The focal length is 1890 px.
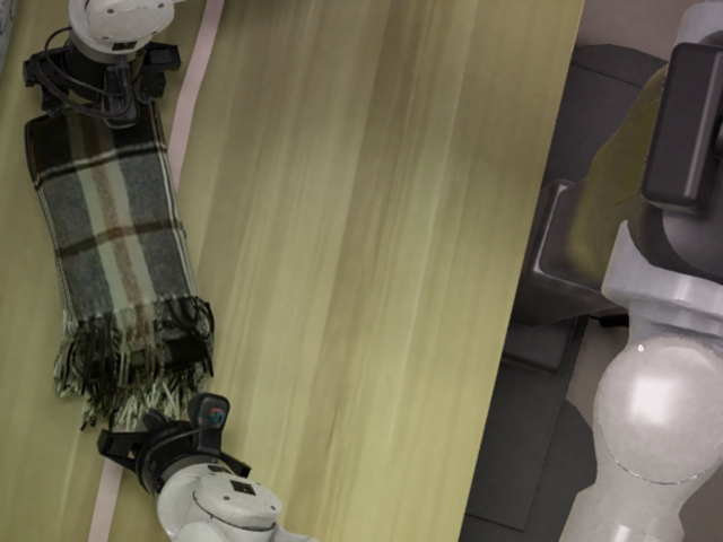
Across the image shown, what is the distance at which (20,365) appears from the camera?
6.304ft

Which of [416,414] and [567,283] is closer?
[416,414]

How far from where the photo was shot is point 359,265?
1.97 meters

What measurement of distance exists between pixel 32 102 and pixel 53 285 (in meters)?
0.19

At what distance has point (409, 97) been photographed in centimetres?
198.6

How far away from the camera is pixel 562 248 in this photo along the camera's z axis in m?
1.98

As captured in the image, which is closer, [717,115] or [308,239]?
[717,115]

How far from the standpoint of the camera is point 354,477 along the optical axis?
194.9 cm

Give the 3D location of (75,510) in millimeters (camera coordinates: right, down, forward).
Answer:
(-290, 243, 1916)

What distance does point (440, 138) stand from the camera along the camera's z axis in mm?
1987

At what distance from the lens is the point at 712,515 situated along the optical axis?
2.74 meters

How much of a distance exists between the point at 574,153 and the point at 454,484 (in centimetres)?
86.4

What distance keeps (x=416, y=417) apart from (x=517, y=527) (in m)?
0.74

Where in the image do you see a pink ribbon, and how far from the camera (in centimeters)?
(206, 50), 196.5 centimeters

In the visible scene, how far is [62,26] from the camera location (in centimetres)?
195.3

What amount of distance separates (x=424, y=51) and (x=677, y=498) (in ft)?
2.22

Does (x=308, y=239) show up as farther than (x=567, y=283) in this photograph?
No

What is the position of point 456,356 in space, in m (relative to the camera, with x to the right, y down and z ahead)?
(0.099, 0.089, 1.970)
